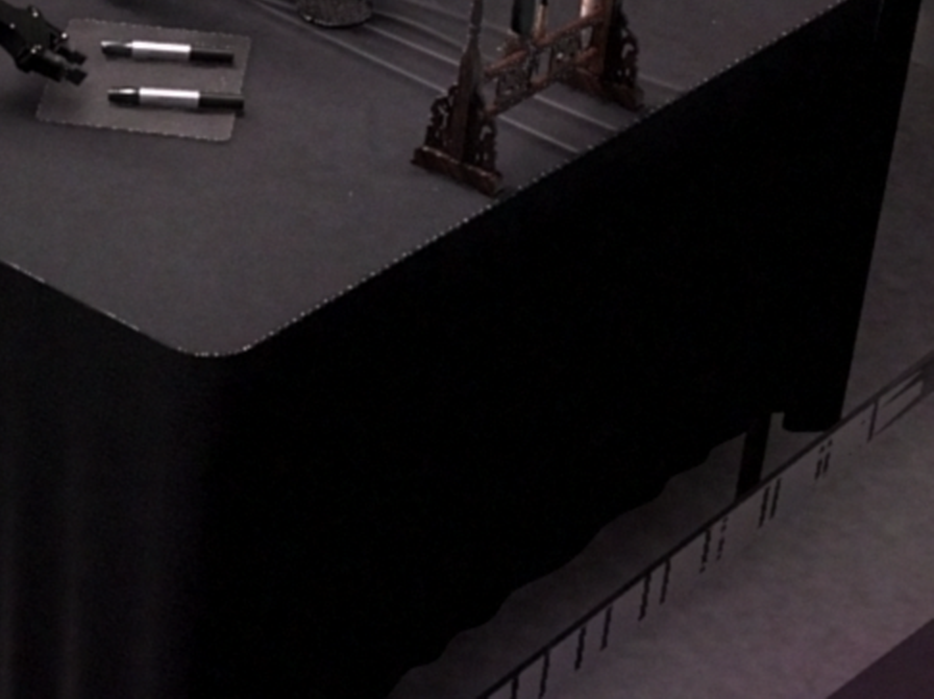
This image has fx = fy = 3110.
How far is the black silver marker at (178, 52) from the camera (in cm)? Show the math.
Real size ≈ 10.5 cm
Endpoints: (133, 49), (234, 56)
Size in pixels = √((234 − 133)² + (56 − 49)²) = 101 px
Distance from the camera = focal length × real size / size in pixels = 3110 × 10.5 / 101 = 323.3 cm
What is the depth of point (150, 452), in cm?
282.1
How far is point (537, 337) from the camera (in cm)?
318.6
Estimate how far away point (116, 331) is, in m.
2.790
